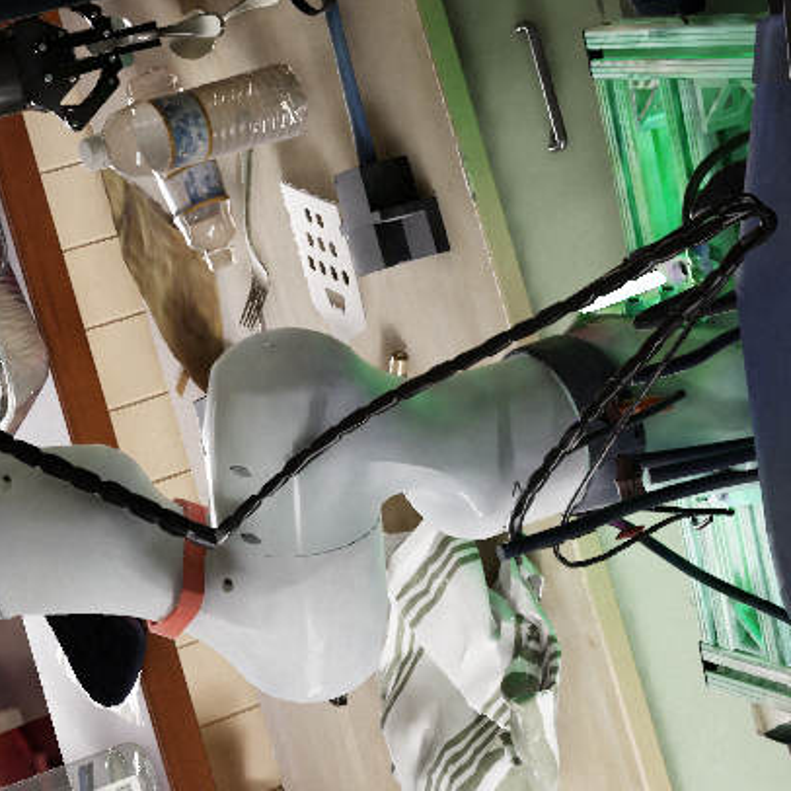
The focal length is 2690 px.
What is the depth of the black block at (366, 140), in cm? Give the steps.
True span ≈ 21.1 cm
Edges: (328, 11), (402, 264)
Span in the image = √((402 - 328)² + (264 - 11)²) = 264 px
Depth = focal length · true span / span in the image = 2690 · 21.1 / 264 = 215.0 cm
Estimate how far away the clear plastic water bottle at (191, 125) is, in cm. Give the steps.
True span ≈ 17.7 cm
Edges: (107, 149), (303, 95)
Span in the image = √((303 - 107)² + (149 - 95)²) = 203 px
Depth = focal length · true span / span in the image = 2690 · 17.7 / 203 = 234.5 cm
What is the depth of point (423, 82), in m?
2.092
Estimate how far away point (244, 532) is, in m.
1.709
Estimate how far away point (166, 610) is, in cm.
172.8
